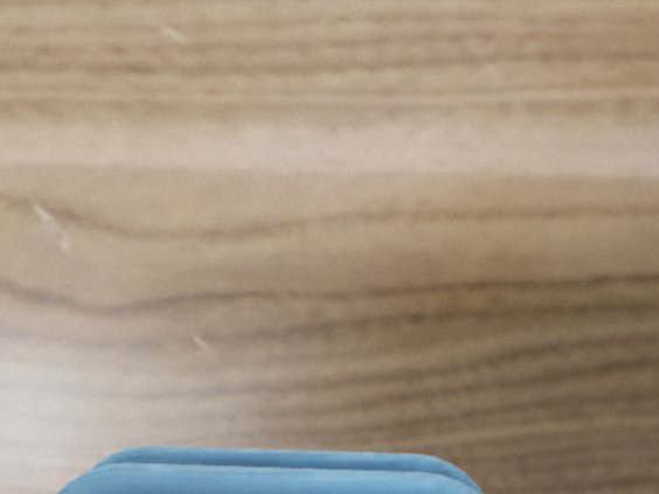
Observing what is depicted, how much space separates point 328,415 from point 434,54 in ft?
0.284

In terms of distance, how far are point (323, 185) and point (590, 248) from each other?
0.063 metres

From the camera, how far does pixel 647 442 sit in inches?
7.12

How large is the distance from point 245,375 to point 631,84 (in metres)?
0.111

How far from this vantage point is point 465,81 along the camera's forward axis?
0.613ft

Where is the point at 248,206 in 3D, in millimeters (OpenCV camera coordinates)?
(-19, -9, 187)

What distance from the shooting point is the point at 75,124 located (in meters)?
0.189

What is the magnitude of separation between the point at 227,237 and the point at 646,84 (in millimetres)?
103

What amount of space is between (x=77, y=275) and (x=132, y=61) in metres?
0.051

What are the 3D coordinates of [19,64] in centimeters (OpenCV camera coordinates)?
(-7.3, -4.3, 19.0)

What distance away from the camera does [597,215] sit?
0.184 meters

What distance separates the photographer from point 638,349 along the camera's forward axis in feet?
0.597

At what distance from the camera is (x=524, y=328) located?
183mm

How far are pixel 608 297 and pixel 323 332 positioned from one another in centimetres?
6.5

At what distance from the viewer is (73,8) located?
19.1 centimetres

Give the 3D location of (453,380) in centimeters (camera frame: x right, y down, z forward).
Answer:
(2.8, 3.0, 18.3)

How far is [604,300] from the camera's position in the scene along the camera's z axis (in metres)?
0.183

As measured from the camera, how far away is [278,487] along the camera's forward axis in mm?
78
